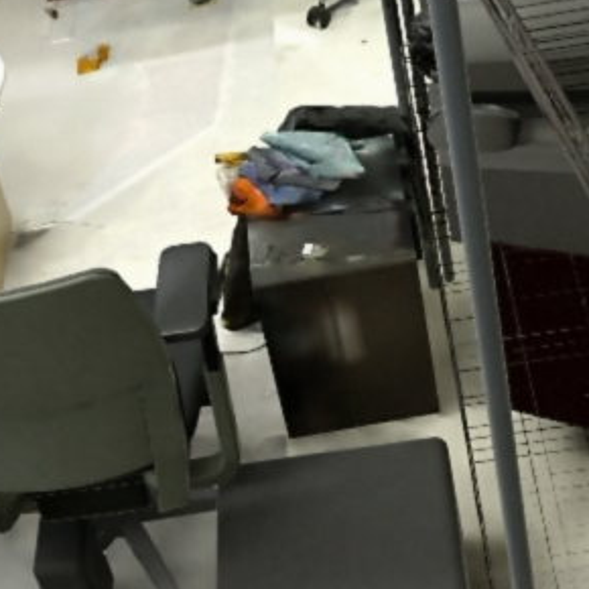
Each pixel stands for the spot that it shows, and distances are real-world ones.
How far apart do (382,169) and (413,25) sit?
41.6 cm

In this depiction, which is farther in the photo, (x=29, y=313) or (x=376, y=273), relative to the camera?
(x=376, y=273)

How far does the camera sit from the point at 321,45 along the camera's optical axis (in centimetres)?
465.6

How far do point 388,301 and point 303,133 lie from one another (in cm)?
42.7

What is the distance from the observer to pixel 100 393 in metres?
2.739

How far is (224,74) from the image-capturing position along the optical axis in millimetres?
4634

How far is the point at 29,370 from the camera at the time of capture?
2.650m

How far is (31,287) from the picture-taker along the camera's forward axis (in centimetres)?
248.6

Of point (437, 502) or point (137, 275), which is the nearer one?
point (437, 502)

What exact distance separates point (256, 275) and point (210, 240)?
33.36 inches

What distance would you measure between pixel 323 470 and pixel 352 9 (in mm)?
2080

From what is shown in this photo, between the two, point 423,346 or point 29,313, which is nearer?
point 29,313

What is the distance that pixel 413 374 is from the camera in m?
3.438

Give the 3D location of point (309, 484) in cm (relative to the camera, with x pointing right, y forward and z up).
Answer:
(2.8, 303.5, -34.9)

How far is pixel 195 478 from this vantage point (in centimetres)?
304.6

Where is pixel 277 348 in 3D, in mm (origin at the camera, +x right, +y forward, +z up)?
(-35, 3358, -110)

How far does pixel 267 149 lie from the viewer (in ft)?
11.378
